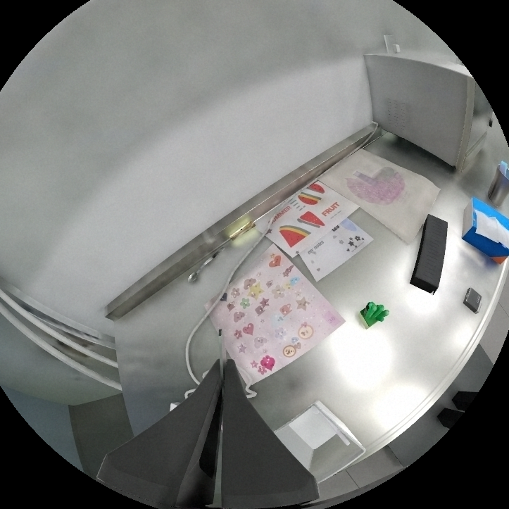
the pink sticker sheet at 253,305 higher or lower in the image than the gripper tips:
Higher.
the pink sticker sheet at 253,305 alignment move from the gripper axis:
Right by 1 in / down by 5 in.
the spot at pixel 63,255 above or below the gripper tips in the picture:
Above.
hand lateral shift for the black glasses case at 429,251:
Right by 14 in.
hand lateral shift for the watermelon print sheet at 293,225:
Right by 5 in.
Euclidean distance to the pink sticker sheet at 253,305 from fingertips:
11 in.
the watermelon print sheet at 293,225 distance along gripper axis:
14 in.
